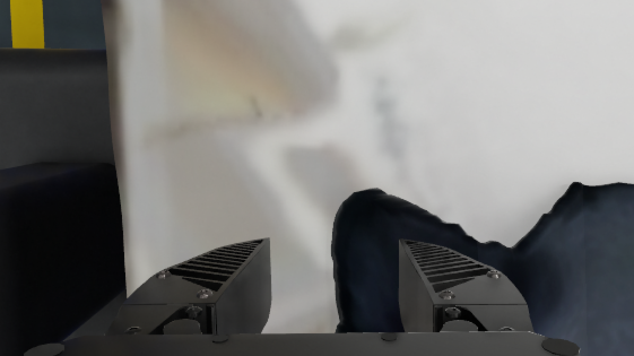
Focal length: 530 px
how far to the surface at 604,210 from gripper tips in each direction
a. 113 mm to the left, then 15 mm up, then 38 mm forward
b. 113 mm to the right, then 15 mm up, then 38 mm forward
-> b.
